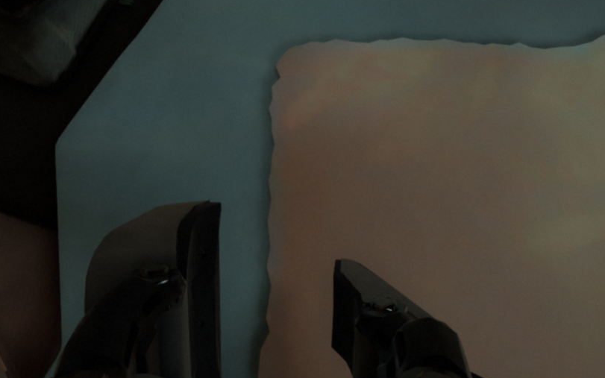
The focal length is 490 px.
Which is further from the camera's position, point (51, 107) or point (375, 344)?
point (51, 107)

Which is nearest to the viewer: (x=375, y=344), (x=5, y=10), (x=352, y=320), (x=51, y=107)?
(x=375, y=344)

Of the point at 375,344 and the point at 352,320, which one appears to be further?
the point at 352,320

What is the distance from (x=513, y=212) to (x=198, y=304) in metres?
0.140

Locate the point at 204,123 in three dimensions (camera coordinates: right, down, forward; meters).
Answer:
(-0.043, -0.029, 0.217)

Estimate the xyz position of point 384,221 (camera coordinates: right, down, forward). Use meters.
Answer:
(0.033, 0.013, 0.199)

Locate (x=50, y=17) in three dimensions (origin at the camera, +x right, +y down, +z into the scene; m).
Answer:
(-0.109, -0.074, 0.213)

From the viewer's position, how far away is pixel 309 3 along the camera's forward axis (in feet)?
0.790

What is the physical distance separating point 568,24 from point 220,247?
19.3 cm

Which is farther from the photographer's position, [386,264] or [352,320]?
[386,264]

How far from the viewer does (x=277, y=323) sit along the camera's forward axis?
0.184 meters

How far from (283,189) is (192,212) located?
0.094 meters

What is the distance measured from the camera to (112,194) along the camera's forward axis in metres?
0.201

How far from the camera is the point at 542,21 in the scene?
238 millimetres

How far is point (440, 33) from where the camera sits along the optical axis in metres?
0.235

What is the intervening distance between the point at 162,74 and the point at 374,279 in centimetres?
15.2

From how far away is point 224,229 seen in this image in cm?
20.0

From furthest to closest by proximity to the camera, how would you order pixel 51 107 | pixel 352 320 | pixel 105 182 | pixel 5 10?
pixel 51 107, pixel 105 182, pixel 5 10, pixel 352 320

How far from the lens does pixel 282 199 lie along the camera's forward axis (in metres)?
0.202

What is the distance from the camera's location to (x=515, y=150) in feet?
0.691

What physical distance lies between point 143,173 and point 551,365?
176 millimetres

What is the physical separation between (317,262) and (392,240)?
0.102 ft

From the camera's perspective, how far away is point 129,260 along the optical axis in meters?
0.098
